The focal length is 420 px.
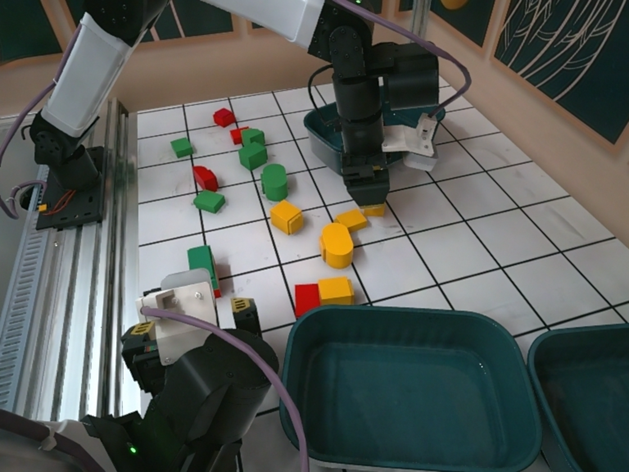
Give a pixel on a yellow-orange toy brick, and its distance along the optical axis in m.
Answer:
[288, 224], 0.625 m

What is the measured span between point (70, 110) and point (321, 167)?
398 mm

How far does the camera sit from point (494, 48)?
0.800 m

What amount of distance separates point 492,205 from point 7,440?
0.672 metres

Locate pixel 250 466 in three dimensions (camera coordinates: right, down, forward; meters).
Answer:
(-0.066, 0.235, 0.423)

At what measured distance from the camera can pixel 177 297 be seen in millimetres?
365

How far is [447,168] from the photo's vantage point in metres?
0.750

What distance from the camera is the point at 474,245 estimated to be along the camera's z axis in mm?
623

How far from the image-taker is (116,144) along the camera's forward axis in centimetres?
86.0

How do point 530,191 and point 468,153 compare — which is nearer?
point 530,191

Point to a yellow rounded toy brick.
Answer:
(338, 253)

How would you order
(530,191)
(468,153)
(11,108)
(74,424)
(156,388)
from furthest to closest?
1. (11,108)
2. (468,153)
3. (530,191)
4. (156,388)
5. (74,424)

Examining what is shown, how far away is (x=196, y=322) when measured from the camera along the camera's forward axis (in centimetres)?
28.2

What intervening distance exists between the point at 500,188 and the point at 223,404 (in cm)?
60.8

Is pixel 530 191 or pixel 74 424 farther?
pixel 530 191

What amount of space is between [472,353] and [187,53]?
0.842 metres

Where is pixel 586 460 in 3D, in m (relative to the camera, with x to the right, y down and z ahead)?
(0.273, 0.226, 0.417)

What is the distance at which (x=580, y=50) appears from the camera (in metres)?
0.623

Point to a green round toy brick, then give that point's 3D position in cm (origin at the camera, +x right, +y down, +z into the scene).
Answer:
(274, 179), at (-6.6, -9.3, 68.5)

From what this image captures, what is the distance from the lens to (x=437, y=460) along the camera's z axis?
16.50 inches
